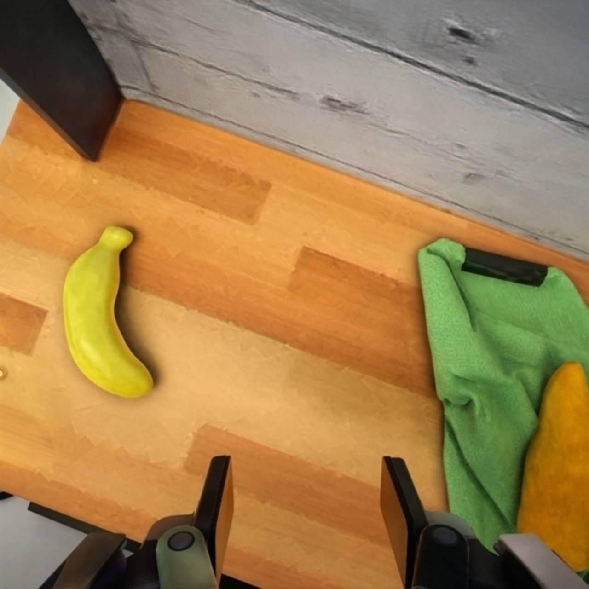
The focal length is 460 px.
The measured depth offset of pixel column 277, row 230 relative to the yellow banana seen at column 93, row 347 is 3.8 centimeters.
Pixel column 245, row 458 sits 26.9 centimeters from the camera.
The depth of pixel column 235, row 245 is 27.7 centimeters.
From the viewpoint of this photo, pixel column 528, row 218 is 25.2 centimeters away.
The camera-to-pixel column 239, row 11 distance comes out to 17.0 centimeters.
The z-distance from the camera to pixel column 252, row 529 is 26.6 centimeters.
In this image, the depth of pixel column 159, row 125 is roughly 28.1 centimeters.
